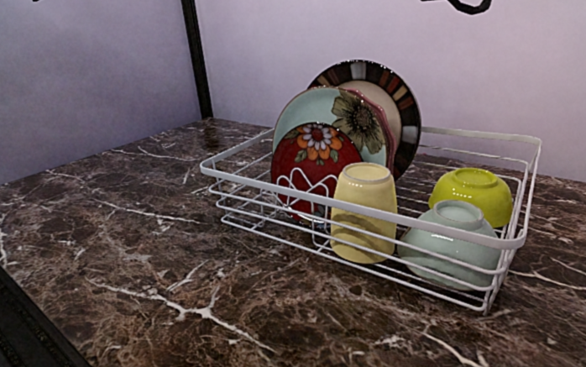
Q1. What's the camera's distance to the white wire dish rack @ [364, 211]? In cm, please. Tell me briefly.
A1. The white wire dish rack @ [364, 211] lies at roughly 38.5 centimeters from the camera.

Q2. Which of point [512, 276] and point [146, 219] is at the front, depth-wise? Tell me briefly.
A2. Between point [512, 276] and point [146, 219], the one closer to the camera is point [512, 276].

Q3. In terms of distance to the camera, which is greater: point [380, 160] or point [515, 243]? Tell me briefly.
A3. Checking point [380, 160] against point [515, 243], the farther from the camera turns out to be point [380, 160].

